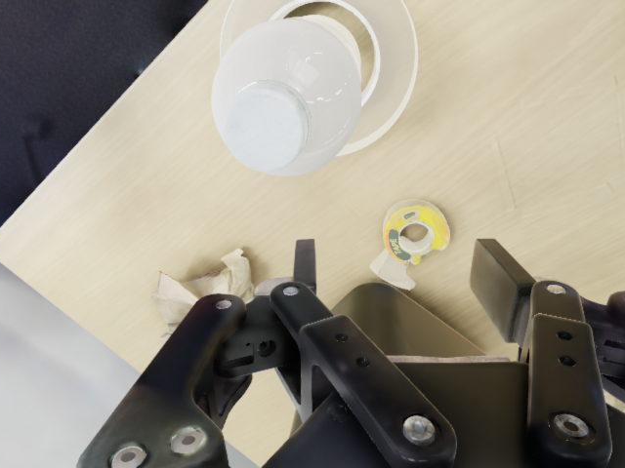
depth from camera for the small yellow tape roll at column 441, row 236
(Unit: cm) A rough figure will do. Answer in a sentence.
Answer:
Its depth is about 34 cm.
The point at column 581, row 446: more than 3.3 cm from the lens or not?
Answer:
yes
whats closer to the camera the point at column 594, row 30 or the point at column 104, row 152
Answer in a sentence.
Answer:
The point at column 594, row 30 is nearer.
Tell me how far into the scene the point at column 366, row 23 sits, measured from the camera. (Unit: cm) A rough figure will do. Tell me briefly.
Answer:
About 26 cm from the camera.
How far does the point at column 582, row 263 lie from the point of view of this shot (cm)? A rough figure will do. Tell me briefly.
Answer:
36 cm, roughly.
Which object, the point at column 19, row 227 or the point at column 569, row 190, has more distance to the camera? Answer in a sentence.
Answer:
The point at column 19, row 227 is more distant.
